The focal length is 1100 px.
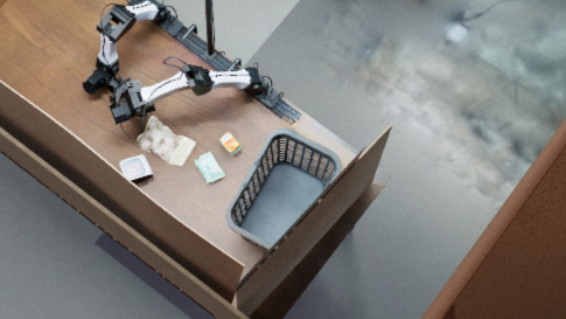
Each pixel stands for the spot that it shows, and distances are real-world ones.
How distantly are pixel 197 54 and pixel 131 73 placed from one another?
0.915 feet

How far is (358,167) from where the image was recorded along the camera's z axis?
3.731 meters

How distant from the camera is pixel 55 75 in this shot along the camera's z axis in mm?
4421

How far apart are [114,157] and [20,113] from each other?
0.632 m

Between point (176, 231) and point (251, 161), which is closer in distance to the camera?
point (176, 231)

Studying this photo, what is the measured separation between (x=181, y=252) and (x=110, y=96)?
84.3 centimetres

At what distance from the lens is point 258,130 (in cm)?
437.9

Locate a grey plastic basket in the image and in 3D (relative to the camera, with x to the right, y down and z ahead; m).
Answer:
[280, 206], at (-0.009, 0.181, 4.256)

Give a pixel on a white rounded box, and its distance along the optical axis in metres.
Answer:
(132, 170), 4.270 metres

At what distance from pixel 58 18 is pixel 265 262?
1.578 metres

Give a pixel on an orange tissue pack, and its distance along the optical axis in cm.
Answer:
(230, 143), 430.4 cm

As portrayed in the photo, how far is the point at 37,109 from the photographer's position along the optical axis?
352.9 cm

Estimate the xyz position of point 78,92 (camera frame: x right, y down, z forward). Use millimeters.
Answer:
(-819, -267, 4401)

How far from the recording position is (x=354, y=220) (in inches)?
168.40

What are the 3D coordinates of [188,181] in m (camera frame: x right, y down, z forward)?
(-0.371, 0.087, 4.302)

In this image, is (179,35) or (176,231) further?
(179,35)

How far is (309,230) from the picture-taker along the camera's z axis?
376.4 centimetres

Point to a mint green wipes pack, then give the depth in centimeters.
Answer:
(209, 166), 430.0 centimeters

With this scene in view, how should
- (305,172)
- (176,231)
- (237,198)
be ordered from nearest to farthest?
(176,231) → (237,198) → (305,172)

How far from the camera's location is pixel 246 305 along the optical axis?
152.09 inches

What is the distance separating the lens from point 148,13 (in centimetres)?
427.6
